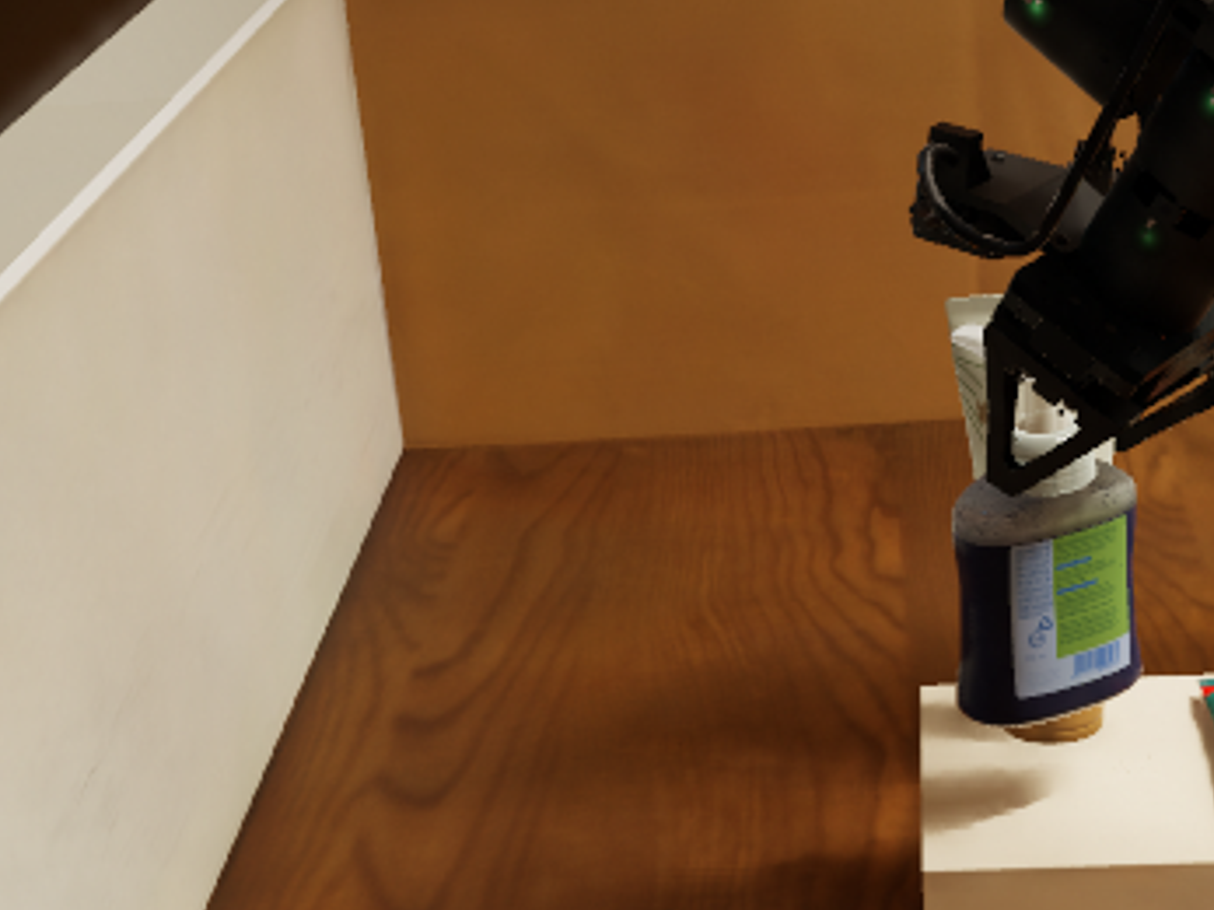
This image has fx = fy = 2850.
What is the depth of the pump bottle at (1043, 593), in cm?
122.8
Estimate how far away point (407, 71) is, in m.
1.93
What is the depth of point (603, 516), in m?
1.88
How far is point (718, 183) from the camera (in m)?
1.94
